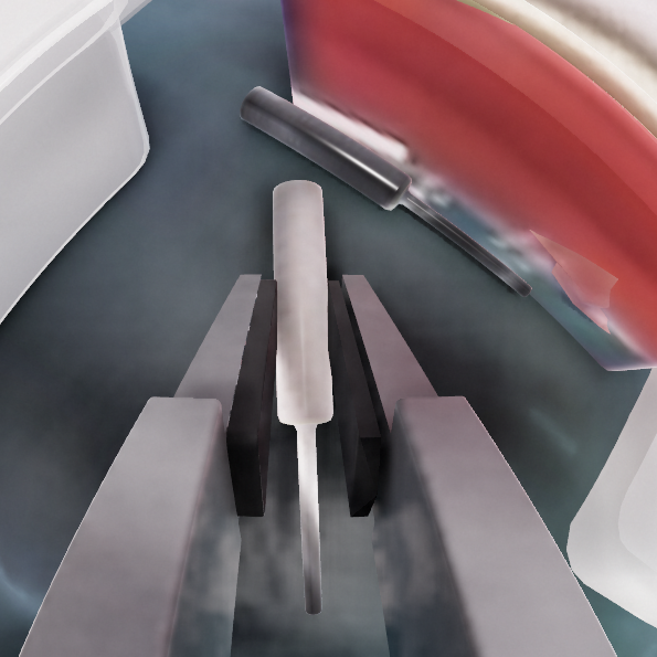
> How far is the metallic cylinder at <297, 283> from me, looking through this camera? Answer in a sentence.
From the lens, the metallic cylinder at <297, 283> is about 3.0 in away.
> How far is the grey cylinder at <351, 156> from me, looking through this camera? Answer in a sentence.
From the lens, the grey cylinder at <351, 156> is about 3.7 in away.
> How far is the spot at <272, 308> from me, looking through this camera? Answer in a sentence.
From the lens, the spot at <272, 308> is about 2.5 in away.
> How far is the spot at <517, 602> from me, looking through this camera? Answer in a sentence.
From the lens, the spot at <517, 602> is about 0.7 in away.
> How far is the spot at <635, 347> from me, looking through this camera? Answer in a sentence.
From the lens, the spot at <635, 347> is about 3.3 in away.
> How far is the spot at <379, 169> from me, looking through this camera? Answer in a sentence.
From the lens, the spot at <379, 169> is about 3.7 in away.
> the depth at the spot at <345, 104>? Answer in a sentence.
The z-distance from the camera to the spot at <345, 104> is 3.5 in.
